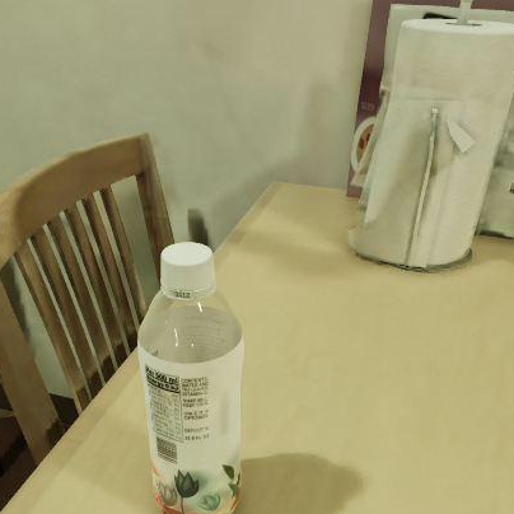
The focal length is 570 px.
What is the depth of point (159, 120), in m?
1.06
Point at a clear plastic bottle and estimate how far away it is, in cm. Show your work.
Pixel: (195, 417)
Endpoints: (146, 411), (240, 407)
Size in pixels = √((240 - 146)² + (411 - 407)²) = 94 px
Physical size ≈ 6.1 cm
Distance from the camera = focal length · physical size / size in pixels = 570 · 6.1 / 94 = 37.0 cm
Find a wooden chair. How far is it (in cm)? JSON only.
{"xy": [28, 391], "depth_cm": 68.9}
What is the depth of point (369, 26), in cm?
85.5
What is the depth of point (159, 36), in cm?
98.3
